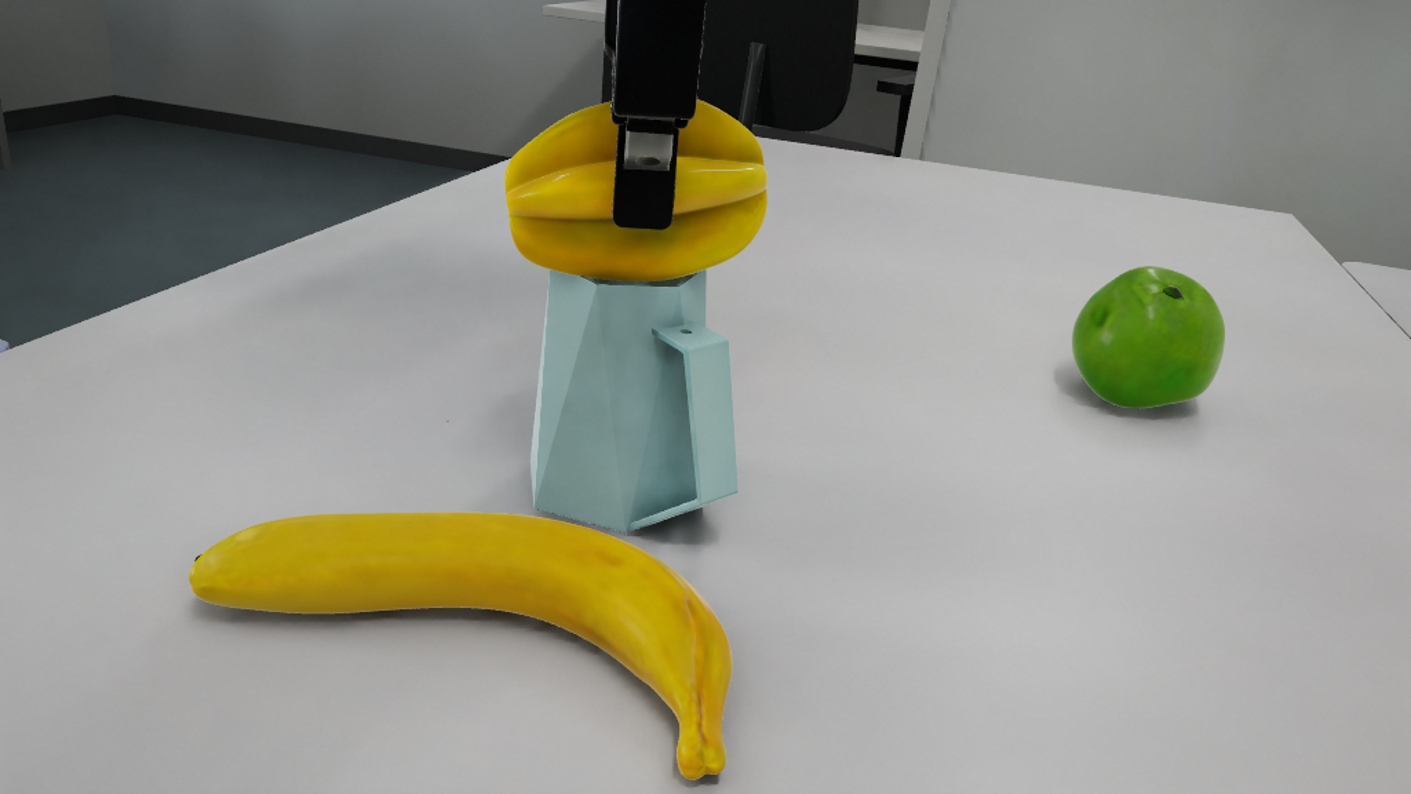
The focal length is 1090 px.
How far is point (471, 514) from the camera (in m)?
0.394
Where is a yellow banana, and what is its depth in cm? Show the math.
Position in the image: (369, 558)
Edges: (275, 519), (728, 686)
Size in pixels = sqrt((728 - 275)**2 + (686 - 519)**2) = 483 px
Actual size ~ 16.9 cm
Depth = focal length * actual size / size in pixels = 1090 * 16.9 / 483 = 38.1 cm
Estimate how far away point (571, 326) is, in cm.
44.0
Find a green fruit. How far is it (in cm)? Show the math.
Position in the image: (1154, 335)
Edges: (1148, 266), (1148, 407)
Size in pixels = 407 - 266 = 141 px
Actual size ~ 8.2 cm
Depth = focal length * actual size / size in pixels = 1090 * 8.2 / 141 = 63.4 cm
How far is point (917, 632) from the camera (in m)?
0.413
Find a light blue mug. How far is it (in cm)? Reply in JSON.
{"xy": [656, 404], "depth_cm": 44.5}
